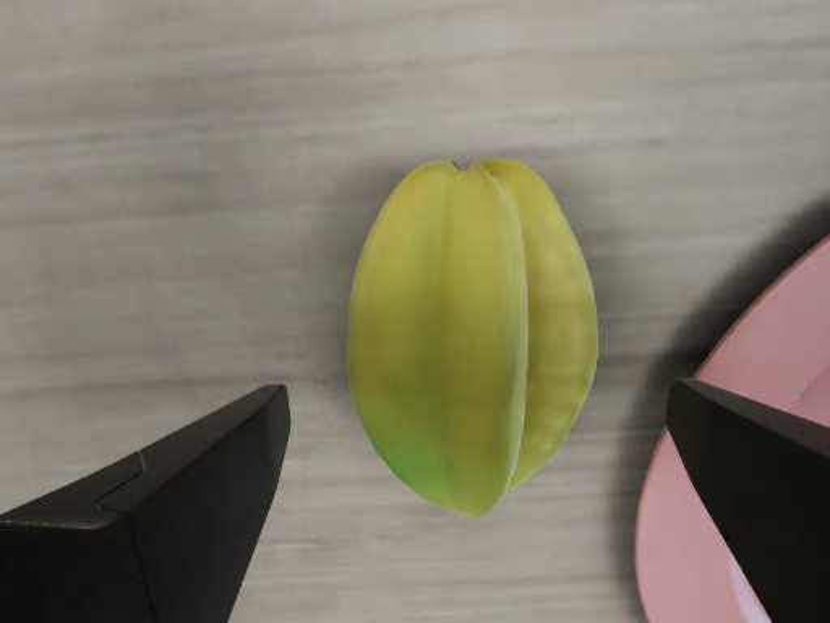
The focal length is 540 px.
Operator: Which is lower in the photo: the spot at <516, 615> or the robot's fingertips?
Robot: the spot at <516, 615>
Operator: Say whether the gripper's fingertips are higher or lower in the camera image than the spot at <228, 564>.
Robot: higher
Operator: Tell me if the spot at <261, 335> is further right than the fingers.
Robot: no
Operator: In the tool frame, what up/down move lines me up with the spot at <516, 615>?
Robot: down by 12.4 cm
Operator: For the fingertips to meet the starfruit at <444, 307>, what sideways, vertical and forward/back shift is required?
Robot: left by 0.7 cm / up by 1.9 cm / forward by 0.9 cm
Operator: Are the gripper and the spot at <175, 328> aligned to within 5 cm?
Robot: no
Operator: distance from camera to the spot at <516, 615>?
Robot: about 20.8 cm
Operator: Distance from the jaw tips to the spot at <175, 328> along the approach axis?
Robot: about 5.4 cm
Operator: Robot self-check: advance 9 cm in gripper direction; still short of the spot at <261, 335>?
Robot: no
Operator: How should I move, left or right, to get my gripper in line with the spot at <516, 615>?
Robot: right
